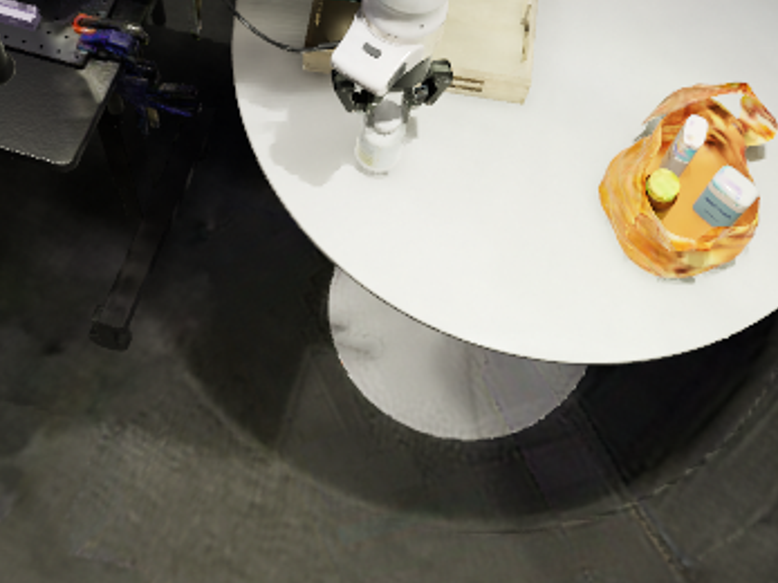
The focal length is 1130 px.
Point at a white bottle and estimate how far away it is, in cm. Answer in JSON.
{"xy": [380, 153], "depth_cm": 138.2}
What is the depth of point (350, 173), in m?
1.444
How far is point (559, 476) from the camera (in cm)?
237.8
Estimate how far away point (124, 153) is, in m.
2.053
